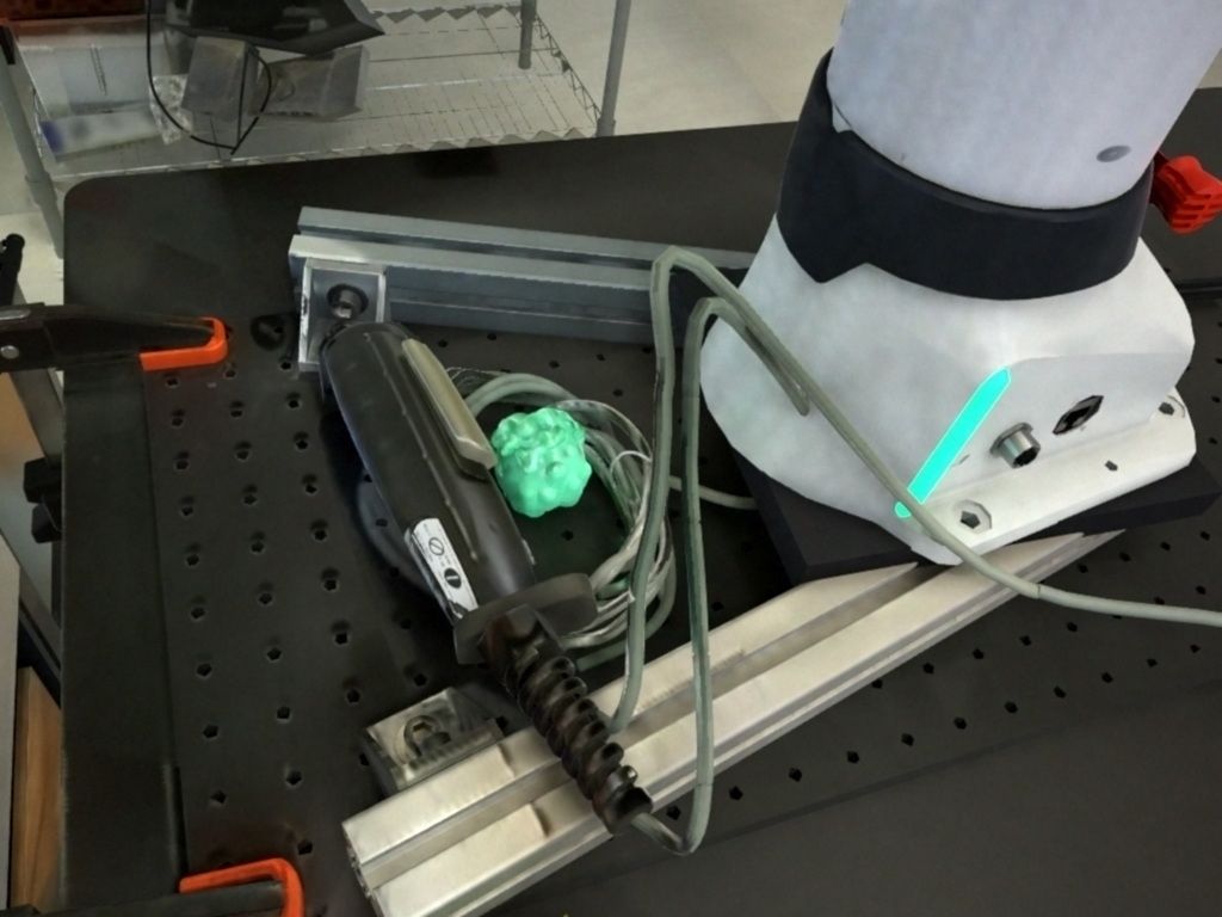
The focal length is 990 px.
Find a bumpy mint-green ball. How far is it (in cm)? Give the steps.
Pixel: (556, 471)
Edge pixels: (532, 413), (550, 509)
Span in the image = √((550 - 532)² + (509 - 413)²) = 98 px
Physical span ≈ 4.1 cm
Distance from the camera = focal length × physical span / span in the image = 990 × 4.1 / 98 = 41.4 cm
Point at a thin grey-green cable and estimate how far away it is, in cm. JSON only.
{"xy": [701, 691], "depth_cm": 29.8}
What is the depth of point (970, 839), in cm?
38.5
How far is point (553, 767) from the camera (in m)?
0.339
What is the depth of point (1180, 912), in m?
0.377
